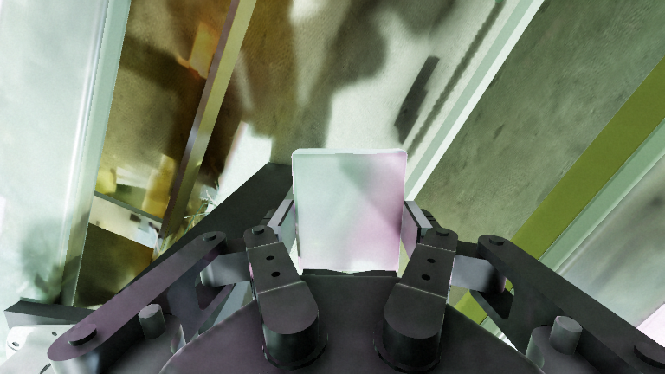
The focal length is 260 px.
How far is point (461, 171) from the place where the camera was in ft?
3.46

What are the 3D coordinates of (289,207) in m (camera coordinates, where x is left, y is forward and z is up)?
(0.023, 0.138, -0.011)

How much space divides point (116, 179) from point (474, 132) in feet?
4.86

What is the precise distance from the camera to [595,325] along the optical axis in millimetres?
62

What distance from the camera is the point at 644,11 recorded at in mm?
863

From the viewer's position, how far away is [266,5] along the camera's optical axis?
890 mm

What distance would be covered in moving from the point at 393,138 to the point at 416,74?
24.0 cm

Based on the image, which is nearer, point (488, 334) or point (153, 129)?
point (488, 334)

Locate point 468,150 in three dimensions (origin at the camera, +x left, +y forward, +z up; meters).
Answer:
(-0.533, 1.026, 0.145)

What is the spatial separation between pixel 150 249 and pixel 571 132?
184.7cm

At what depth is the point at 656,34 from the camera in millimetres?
882

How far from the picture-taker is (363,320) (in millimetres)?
66

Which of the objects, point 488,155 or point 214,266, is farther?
point 488,155

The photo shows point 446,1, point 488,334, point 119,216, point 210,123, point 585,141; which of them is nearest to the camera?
point 488,334

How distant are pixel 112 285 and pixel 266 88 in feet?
4.07

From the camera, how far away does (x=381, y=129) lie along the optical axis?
3.317 feet

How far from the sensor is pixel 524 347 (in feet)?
0.26
